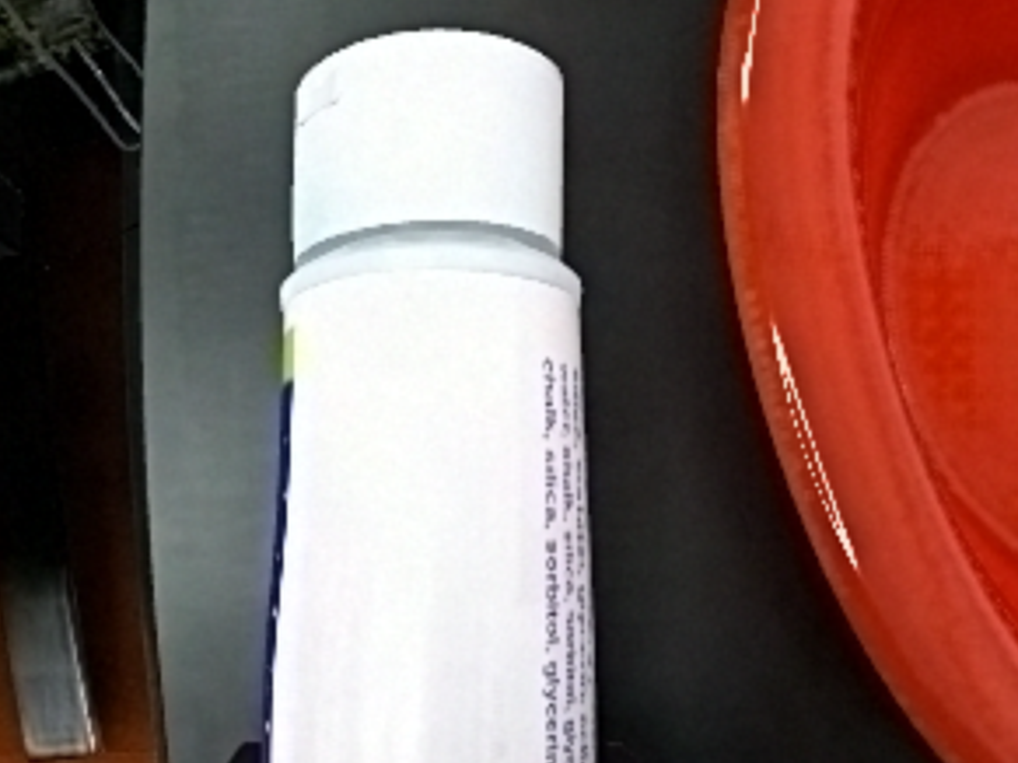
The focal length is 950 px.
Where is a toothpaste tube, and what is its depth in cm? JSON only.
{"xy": [421, 526], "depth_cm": 8.4}
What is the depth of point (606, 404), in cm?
14.1
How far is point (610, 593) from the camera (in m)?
0.140
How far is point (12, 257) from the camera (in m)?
0.842
